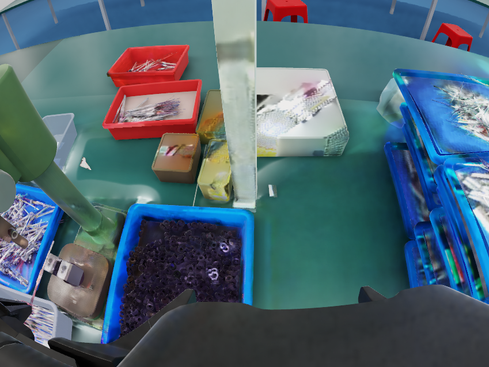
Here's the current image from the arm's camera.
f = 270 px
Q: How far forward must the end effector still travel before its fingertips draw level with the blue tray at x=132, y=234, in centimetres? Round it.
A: about 25cm
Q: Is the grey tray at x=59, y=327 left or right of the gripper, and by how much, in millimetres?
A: left: 309mm
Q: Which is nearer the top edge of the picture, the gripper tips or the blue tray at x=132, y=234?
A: the blue tray at x=132, y=234
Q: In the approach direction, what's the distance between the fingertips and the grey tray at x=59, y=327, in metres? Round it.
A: about 0.09m
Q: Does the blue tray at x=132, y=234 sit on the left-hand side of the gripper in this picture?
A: yes
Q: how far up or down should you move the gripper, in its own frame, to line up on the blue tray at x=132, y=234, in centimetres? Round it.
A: down: 11cm
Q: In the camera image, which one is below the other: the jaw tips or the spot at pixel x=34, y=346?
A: the spot at pixel x=34, y=346
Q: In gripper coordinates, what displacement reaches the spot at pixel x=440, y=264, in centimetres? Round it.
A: right: 26cm / down: 13cm / forward: 17cm
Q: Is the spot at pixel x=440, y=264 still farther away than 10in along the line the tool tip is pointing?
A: no
